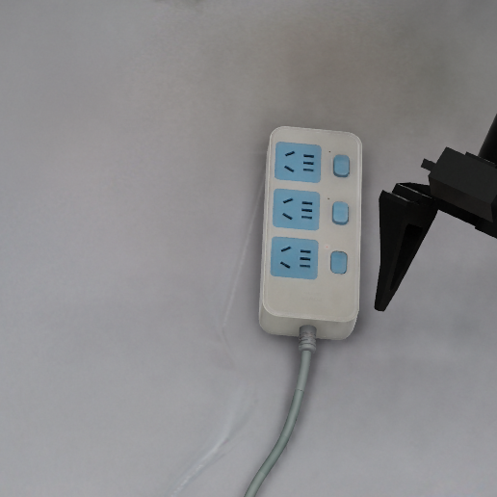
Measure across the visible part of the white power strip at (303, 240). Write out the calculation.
Real size ≈ 7.1 cm
Opposite edges: (263, 238), (360, 243)
Size in the image = sqrt((360 - 263)^2 + (243 - 238)^2) = 97 px
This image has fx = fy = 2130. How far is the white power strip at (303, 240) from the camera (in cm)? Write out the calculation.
Depth = focal length * real size / size in the image = 2130 * 7.1 / 97 = 155.9 cm
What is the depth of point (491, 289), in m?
1.584
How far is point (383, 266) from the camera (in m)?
1.358
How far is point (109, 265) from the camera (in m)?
1.576
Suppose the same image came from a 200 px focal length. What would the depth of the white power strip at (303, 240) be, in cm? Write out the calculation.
Depth = focal length * real size / size in the image = 200 * 7.1 / 97 = 14.6 cm
